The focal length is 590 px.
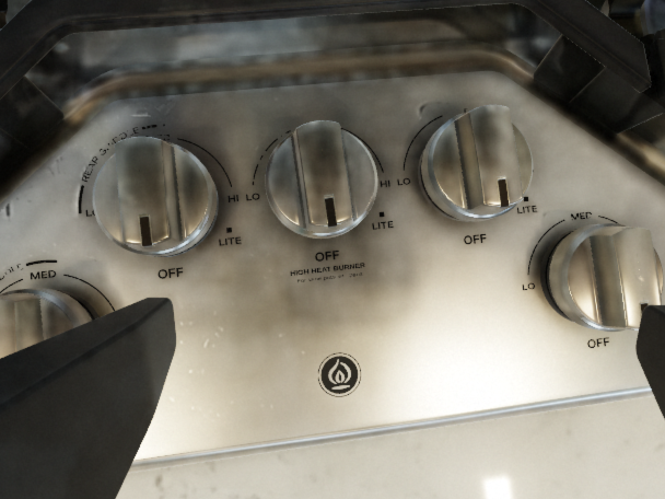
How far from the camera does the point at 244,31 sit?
11.12 inches

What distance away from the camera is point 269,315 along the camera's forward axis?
239mm

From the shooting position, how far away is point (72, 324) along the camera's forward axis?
213mm

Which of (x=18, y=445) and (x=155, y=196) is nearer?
(x=18, y=445)

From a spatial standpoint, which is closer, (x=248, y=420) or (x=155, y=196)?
(x=155, y=196)

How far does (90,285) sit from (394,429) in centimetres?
13.4

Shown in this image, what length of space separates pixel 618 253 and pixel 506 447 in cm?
9.7

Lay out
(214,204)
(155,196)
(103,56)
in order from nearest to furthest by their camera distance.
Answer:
1. (155,196)
2. (214,204)
3. (103,56)

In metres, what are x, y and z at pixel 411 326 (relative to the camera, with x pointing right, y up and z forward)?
(0.033, -0.032, 0.241)

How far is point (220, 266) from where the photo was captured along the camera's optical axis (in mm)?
239

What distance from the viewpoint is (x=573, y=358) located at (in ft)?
0.797

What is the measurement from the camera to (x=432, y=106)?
0.801 ft

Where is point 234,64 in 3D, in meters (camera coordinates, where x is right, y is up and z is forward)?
(-0.046, 0.088, 0.278)

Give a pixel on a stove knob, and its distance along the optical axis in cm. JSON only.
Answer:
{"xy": [340, 189], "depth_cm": 20.2}

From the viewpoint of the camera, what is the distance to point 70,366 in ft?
0.254

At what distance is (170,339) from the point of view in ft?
0.355

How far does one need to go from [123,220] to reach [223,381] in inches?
3.03

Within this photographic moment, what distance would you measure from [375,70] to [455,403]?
0.143 meters
